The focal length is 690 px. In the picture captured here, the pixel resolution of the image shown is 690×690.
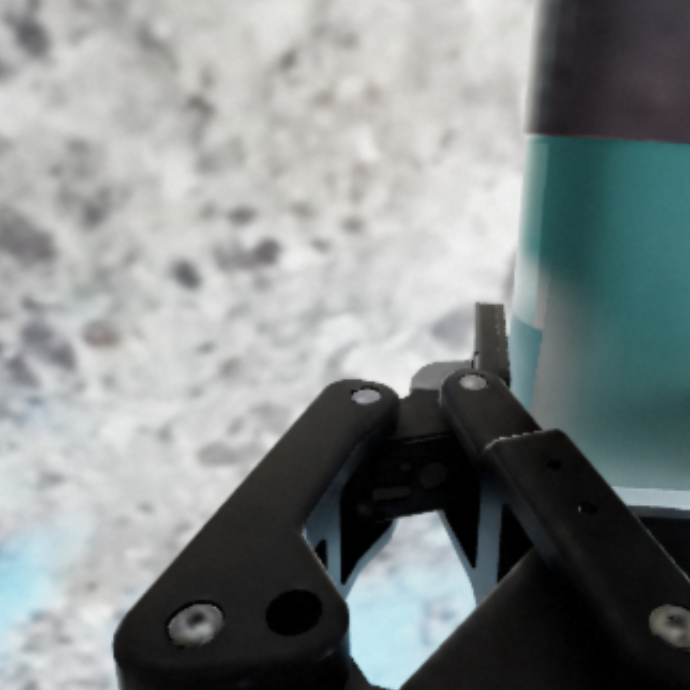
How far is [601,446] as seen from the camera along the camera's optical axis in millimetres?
129

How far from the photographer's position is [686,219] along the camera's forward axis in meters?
0.11

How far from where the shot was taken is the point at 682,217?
0.369 ft

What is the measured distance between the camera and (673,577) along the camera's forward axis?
0.08 metres

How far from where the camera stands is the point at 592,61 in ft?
0.36

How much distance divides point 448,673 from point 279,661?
17 millimetres

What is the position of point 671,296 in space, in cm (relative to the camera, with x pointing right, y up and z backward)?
(5.9, 0.8, -11.7)

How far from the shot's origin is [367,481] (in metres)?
0.12

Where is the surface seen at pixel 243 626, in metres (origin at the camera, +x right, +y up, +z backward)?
(-0.010, -0.028, -0.080)

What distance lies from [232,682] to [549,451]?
0.05 metres

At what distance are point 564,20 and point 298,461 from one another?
8.6 centimetres

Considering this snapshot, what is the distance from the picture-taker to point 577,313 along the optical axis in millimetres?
123

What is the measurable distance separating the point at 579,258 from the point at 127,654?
8.8 centimetres

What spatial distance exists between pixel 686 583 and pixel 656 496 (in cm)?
6.0

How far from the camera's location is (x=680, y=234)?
0.372ft

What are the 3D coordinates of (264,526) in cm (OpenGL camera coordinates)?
(-0.9, -2.2, -9.3)

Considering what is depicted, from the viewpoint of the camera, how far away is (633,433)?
5.00 inches
